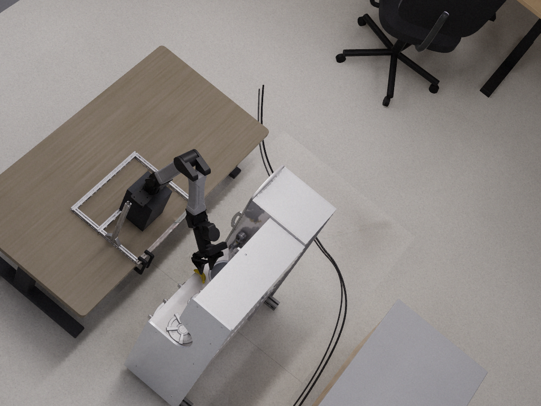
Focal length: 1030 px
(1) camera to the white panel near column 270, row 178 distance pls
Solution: 14 ft.
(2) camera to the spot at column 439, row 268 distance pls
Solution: 18 ft.
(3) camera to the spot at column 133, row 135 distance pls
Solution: 16 ft.
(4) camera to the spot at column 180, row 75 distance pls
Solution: 17 ft.
